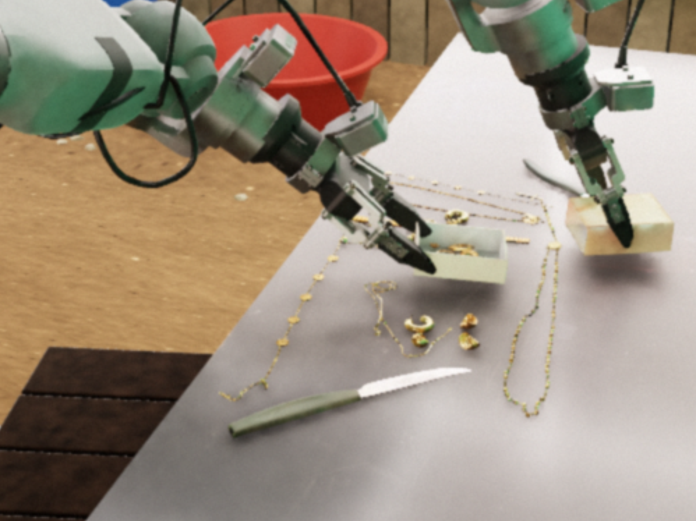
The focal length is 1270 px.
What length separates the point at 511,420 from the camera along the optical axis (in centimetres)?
99.5

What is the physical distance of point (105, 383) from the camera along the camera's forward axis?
150.2 centimetres

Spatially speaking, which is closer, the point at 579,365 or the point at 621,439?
the point at 621,439

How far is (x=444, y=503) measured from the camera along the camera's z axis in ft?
2.971

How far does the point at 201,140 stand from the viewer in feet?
3.646

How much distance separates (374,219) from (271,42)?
0.175 metres

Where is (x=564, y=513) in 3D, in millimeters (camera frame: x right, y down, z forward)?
(154, 180, 893)

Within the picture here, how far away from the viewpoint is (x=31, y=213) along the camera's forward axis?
2.893m

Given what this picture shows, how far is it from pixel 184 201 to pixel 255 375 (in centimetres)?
192.0

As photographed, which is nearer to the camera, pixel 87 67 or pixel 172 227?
pixel 87 67

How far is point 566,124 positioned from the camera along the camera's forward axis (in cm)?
114.2

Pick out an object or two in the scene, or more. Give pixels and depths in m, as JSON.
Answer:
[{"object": "serrated table knife", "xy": [250, 422], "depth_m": 0.984}, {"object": "small white box tray", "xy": [463, 268], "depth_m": 1.154}, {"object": "cream box sleeve", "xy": [583, 226], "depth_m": 1.252}]

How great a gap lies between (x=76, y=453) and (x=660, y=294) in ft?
2.132

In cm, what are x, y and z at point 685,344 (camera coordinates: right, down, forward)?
(29.3, 7.3, 108.9)

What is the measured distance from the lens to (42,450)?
139.3cm

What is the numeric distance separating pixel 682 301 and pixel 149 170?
2.106 meters

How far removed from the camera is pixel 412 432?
3.225 feet
